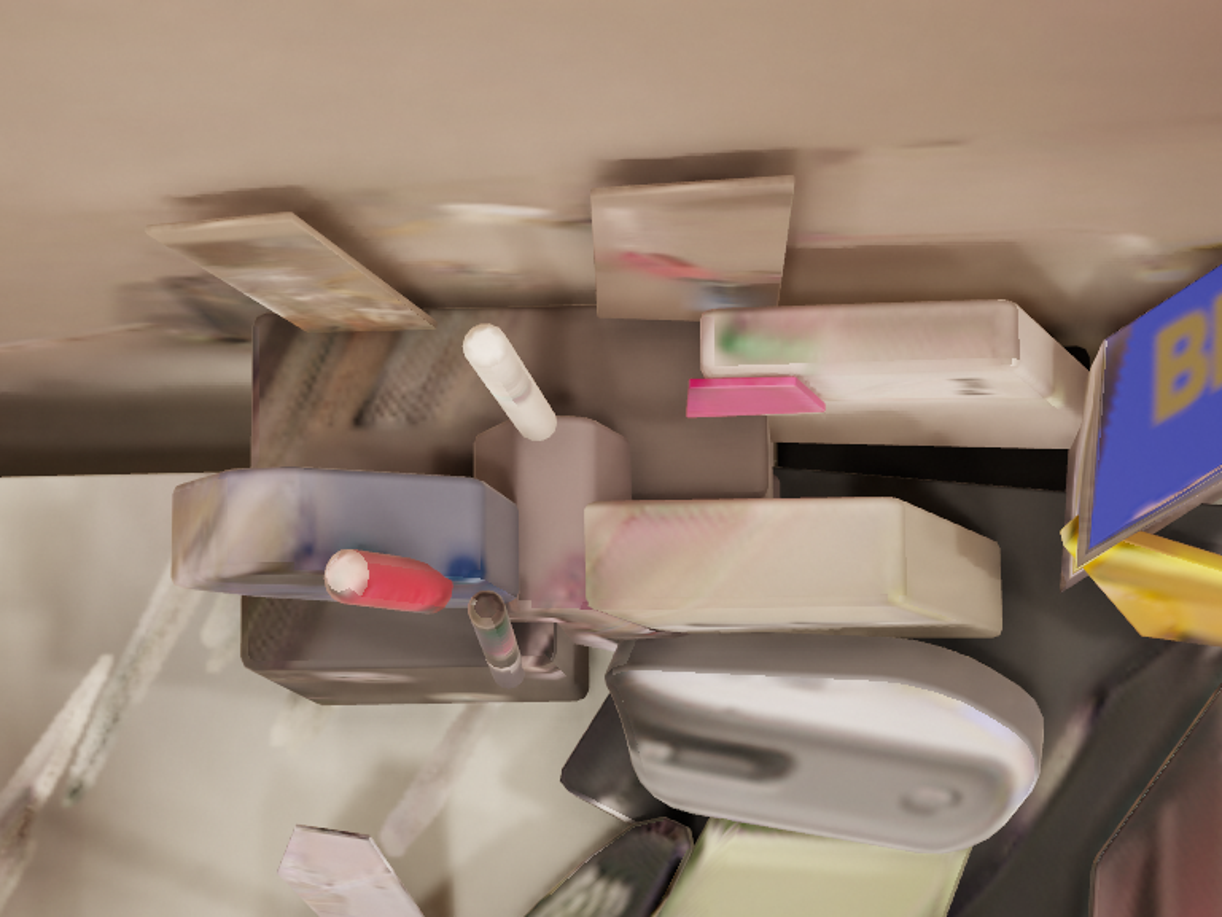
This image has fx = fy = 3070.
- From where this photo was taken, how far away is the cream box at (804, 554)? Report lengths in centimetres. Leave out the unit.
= 61.6
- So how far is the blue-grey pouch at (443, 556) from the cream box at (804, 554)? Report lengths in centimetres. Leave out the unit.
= 8.0
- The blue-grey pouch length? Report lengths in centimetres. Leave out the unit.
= 6.9
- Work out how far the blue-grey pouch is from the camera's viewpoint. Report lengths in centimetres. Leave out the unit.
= 57.7
